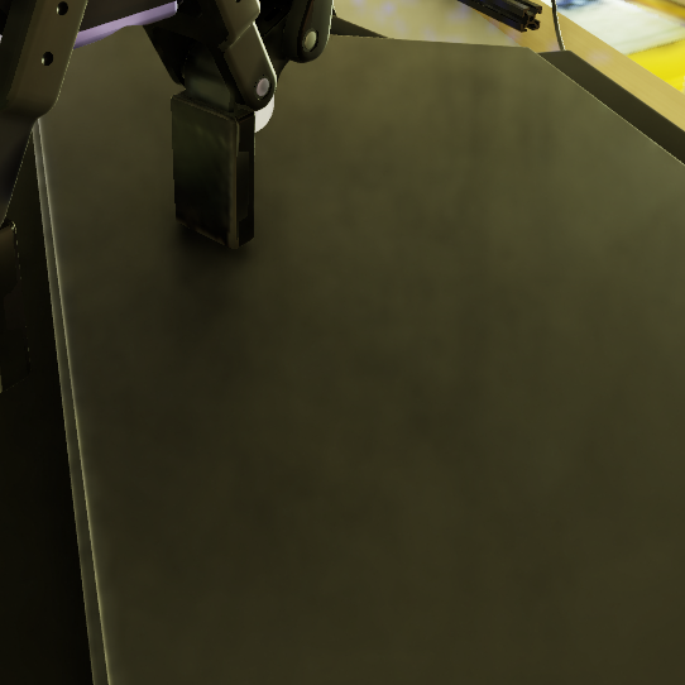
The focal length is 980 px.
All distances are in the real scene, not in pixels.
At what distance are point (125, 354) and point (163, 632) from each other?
0.070m

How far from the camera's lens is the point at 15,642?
21.7cm

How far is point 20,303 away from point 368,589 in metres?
0.087

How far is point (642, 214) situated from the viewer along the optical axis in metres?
0.313

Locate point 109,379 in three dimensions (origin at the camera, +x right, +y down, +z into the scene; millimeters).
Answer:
(-47, 7, 202)

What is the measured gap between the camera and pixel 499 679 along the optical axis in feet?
0.528

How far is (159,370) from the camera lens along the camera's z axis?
0.680ft

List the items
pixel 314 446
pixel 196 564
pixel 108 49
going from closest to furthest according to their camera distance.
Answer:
pixel 196 564
pixel 314 446
pixel 108 49

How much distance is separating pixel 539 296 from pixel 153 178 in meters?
0.113

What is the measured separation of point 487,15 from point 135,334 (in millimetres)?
684

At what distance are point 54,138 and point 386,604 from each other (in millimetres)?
183

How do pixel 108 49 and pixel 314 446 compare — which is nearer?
pixel 314 446

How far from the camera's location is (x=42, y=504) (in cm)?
24.7

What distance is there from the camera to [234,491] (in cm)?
18.3

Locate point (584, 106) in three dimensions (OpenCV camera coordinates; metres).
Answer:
(0.099, -0.097, 0.390)

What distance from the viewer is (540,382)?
0.745ft

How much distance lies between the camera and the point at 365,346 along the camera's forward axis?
227mm

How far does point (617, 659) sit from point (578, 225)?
15.9 centimetres

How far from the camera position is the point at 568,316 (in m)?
0.253

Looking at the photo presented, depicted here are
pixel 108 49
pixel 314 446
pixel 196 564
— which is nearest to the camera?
pixel 196 564

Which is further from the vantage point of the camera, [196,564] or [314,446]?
[314,446]

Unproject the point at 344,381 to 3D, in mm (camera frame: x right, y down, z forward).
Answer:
(1, 8, 215)
